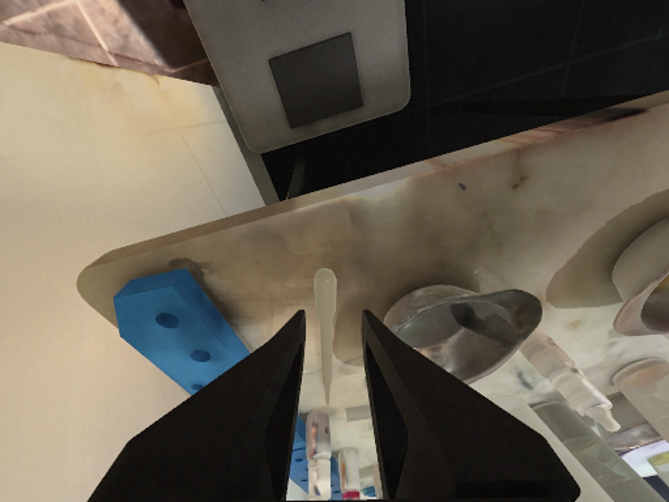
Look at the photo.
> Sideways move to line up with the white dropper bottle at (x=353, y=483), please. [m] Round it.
Right: 0.02 m.
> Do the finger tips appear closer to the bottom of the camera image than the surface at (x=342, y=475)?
No.
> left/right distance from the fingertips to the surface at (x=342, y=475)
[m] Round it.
Right: 0.01 m.
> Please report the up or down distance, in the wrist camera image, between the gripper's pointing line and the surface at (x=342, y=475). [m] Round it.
Down: 0.26 m.
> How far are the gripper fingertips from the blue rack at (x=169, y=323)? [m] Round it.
~0.09 m.
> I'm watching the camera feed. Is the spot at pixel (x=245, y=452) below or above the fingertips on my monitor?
Below.
